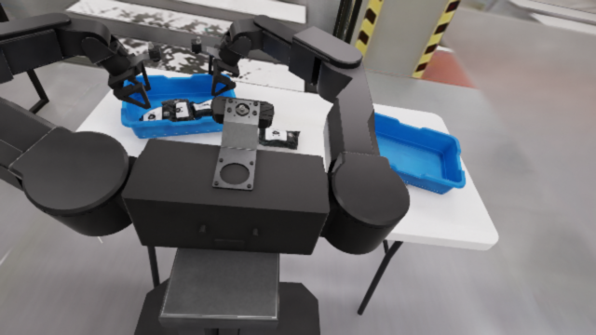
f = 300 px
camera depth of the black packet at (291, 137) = 92.9 centimetres.
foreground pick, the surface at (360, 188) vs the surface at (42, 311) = The surface at (360, 188).
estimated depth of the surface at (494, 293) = 154.7 centimetres.
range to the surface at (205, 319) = 40.0 centimetres.
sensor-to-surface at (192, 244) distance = 44.9 centimetres.
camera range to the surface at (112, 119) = 89.6 centimetres.
